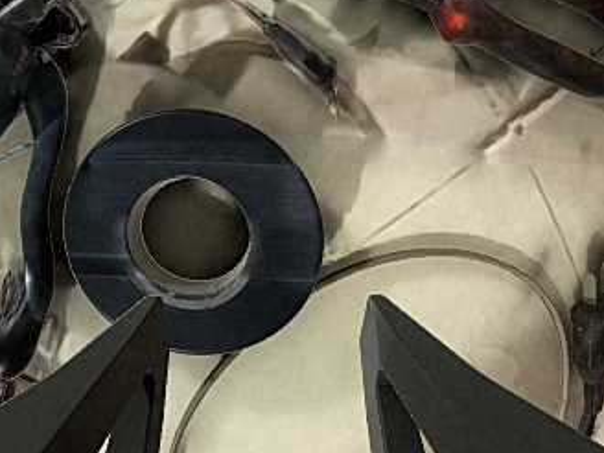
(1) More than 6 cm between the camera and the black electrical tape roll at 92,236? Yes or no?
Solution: Yes
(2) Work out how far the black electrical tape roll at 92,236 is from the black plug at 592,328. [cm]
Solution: 17.2 cm
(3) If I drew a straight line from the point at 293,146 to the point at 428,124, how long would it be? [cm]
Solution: 4.5 cm
